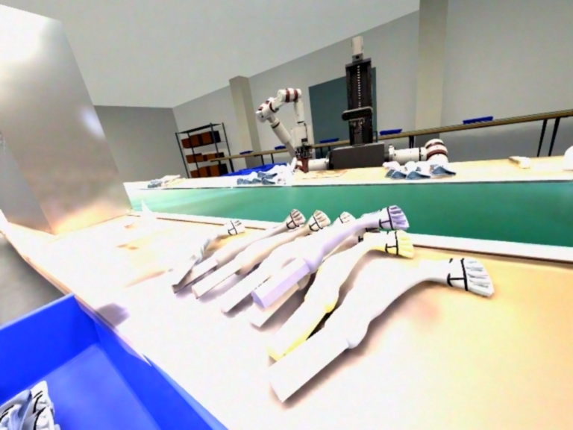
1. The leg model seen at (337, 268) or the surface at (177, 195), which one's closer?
the leg model seen at (337, 268)
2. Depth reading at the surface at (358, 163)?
~1.208 m
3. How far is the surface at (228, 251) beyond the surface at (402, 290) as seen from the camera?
~0.121 m
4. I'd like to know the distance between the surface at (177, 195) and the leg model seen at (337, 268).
~1.133 m
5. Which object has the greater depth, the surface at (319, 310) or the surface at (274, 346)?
the surface at (319, 310)
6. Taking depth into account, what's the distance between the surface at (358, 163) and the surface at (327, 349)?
~1.163 m
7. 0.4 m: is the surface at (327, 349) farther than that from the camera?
no
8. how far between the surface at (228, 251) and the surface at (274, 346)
~0.188 m
